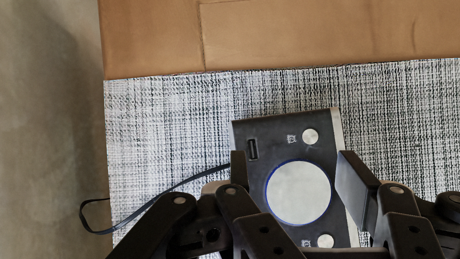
Along the approach direction, how far is the clock power cable past the fingertips in cm? approx. 8.3 centimetres
would 8.5 centimetres of forward travel leave the gripper short of the surface at (88,258) yes
How far does the hand need to go straight ahead to be even with the surface at (46,224) in cm? approx. 10.6 centimetres
Robot, is the surface at (205,150) under 5.2 centimetres from your finger tips? no
vertical offset, wrist-cam image, gripper line to the clock power cable
[cm] down by 4.3 centimetres
Sideways distance, fingertips to the clock power cable in cm? left by 4.5 centimetres
